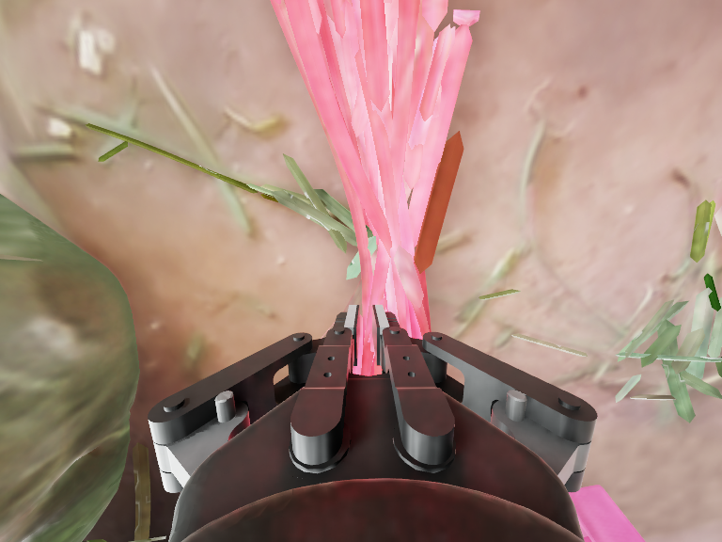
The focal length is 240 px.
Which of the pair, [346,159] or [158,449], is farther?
[346,159]

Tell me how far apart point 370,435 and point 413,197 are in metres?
0.137

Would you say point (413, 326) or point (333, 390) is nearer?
point (333, 390)

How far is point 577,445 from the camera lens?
64 millimetres

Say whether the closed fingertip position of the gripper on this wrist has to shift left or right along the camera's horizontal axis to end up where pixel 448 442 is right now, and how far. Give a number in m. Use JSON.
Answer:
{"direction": "right", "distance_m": 0.016}

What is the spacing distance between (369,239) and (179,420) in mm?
129

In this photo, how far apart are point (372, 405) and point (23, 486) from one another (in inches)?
9.47

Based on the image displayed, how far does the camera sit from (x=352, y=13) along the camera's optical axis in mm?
133

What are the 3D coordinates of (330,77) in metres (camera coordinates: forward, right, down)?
(0.152, -0.020, -0.124)

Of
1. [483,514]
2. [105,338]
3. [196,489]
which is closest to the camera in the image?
[483,514]

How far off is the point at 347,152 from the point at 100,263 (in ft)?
0.709

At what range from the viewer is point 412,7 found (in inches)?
5.21

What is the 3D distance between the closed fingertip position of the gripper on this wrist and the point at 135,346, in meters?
0.209

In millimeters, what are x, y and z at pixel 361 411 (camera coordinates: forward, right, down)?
(68, 0, 40)

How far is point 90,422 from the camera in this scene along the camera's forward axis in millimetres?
176

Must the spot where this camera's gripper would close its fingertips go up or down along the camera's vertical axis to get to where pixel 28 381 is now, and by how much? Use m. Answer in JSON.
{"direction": "down", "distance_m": 0.033}

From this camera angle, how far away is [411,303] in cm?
17.3

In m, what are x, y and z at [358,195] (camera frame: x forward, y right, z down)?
(0.155, -0.002, -0.050)

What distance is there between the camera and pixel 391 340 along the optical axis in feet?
0.347

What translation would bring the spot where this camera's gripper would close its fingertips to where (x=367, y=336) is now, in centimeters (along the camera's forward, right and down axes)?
(2.6, 0.1, 1.6)

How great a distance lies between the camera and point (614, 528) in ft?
0.696

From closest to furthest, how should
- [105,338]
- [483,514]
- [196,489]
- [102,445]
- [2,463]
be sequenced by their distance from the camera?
[483,514], [196,489], [2,463], [105,338], [102,445]

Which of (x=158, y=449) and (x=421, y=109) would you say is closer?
(x=158, y=449)

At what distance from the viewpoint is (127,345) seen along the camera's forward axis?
0.646ft

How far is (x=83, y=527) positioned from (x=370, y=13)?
464 mm

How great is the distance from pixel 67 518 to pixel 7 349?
18.2 centimetres

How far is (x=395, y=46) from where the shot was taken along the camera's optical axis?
13.8cm
